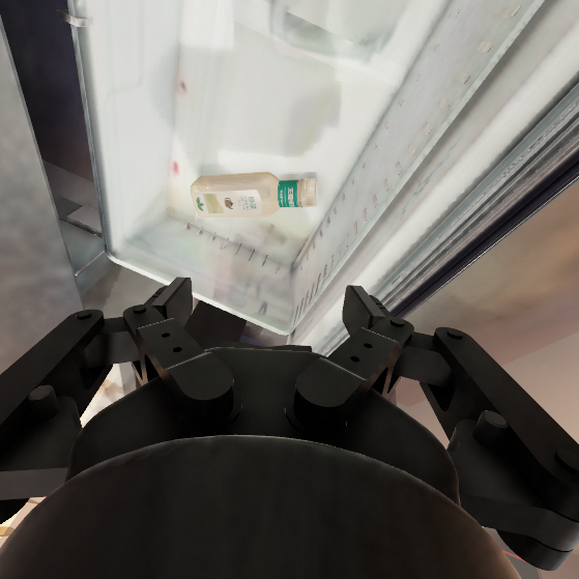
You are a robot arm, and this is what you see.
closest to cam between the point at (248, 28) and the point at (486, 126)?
The point at (486, 126).
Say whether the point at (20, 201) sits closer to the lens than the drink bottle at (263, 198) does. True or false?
True.
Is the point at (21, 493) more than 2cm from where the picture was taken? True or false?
True.
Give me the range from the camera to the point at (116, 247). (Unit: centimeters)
41.6cm.
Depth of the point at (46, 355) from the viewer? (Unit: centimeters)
7.2cm.
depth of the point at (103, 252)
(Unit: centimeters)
44.2cm.
